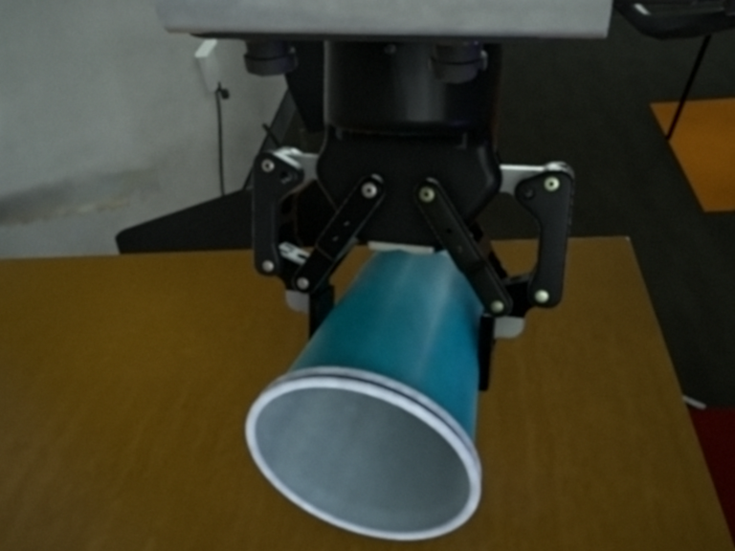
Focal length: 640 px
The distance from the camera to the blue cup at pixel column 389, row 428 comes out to 0.32 m.
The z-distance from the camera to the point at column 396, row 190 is 0.28 m.
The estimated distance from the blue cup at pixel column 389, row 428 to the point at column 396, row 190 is 0.12 m.
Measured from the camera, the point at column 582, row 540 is 0.31 m away.
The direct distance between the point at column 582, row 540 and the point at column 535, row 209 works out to 0.17 m.
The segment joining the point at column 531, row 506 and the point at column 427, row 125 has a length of 0.20 m.
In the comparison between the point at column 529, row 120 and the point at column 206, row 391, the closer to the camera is the point at column 206, row 391.
